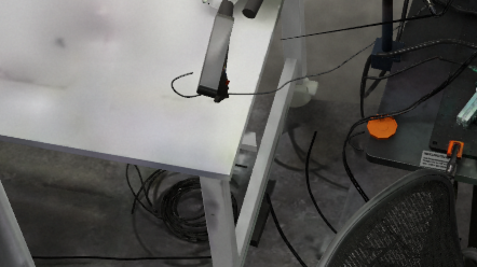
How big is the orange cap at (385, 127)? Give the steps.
Physical size ≈ 6.1 cm
Edge pixels: (369, 131), (397, 126)
Size in pixels = sqrt((397 - 369)^2 + (131 - 126)^2) = 28 px
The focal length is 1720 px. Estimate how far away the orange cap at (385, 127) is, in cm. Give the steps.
Depth = focal length * physical size / size in pixels = 1720 * 6.1 / 28 = 374.7 cm
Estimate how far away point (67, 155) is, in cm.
461.3
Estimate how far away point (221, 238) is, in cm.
391.1
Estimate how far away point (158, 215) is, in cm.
447.5
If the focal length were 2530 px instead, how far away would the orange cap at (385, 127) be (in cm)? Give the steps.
Depth = focal length * physical size / size in pixels = 2530 * 6.1 / 28 = 551.2 cm
